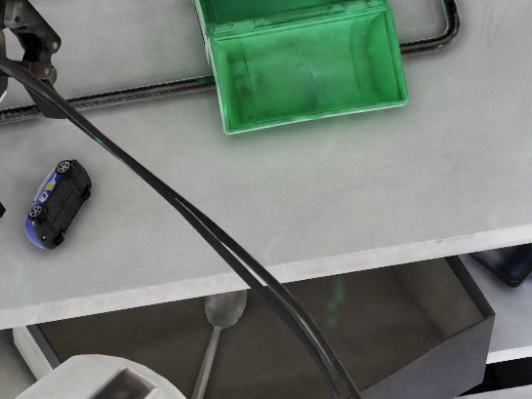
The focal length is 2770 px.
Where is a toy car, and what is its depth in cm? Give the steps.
Location: (76, 186)
Edge pixels: (37, 191), (76, 214)
Span in pixels = sqrt((76 - 37)^2 + (214 - 191)^2) = 45 px
Actual span ≈ 3.4 cm
Depth = focal length * actual span / span in pixels = 2770 * 3.4 / 45 = 209.3 cm
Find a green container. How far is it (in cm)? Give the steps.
Location: (274, 11)
Edge pixels: (203, 39), (388, 4)
Span in pixels = sqrt((388 - 203)^2 + (39 - 4)^2) = 188 px
Actual span ≈ 13.8 cm
Depth = focal length * actual span / span in pixels = 2770 * 13.8 / 188 = 203.3 cm
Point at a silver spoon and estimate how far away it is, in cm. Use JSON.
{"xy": [216, 309], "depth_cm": 219.3}
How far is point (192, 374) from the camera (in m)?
2.166
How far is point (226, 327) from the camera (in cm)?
218.1
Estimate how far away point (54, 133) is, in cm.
205.2
